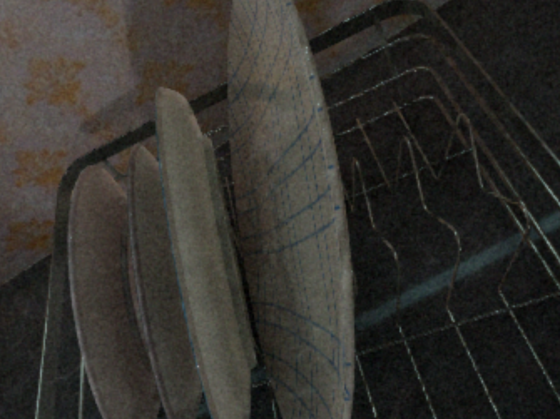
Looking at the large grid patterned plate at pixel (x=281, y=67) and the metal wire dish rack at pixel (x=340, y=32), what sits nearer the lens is the large grid patterned plate.
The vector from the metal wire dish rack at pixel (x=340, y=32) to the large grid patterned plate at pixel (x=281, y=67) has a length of 13.6cm.
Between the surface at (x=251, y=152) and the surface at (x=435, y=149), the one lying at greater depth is the surface at (x=435, y=149).
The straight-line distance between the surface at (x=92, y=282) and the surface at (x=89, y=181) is 7.0cm.
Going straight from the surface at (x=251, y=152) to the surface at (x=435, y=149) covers 14.8cm.
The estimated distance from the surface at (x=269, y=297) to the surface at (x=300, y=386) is 7.6cm.
